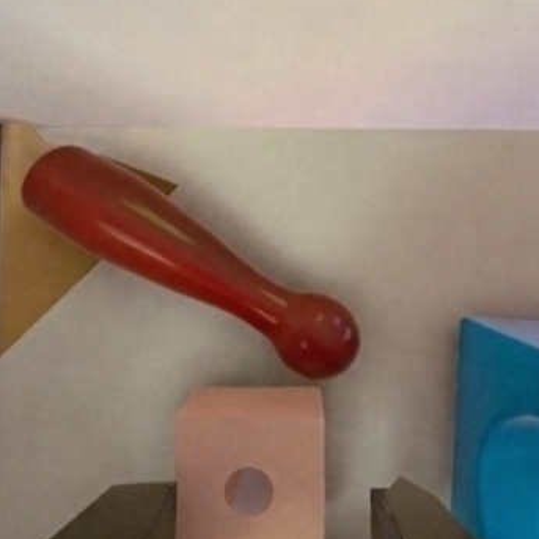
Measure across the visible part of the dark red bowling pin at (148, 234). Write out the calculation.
Actual size ≈ 7.0 cm
Edges: (31, 167), (356, 355)
Size in the image = √((356 − 31)² + (355 − 167)²) = 375 px
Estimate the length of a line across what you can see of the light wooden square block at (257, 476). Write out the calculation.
Actual size ≈ 2.9 cm
Edges: (174, 476), (323, 476)
Size in the image = 323 − 174 = 149 px
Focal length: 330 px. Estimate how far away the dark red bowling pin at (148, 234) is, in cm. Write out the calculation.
Distance = focal length × actual size ÷ size in the image = 330 × 7.0 ÷ 375 = 6.2 cm
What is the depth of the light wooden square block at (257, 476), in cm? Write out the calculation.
Distance = focal length × actual size ÷ size in the image = 330 × 2.9 ÷ 149 = 6.4 cm
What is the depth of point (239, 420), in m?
0.065
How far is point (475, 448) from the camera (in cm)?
6.9
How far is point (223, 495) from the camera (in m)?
0.065
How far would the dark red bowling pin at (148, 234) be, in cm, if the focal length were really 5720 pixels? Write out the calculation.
Distance = focal length × actual size ÷ size in the image = 5720 × 7.0 ÷ 375 = 106.8 cm
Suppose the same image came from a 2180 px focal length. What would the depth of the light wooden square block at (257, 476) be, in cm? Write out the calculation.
Distance = focal length × actual size ÷ size in the image = 2180 × 2.9 ÷ 149 = 42.4 cm
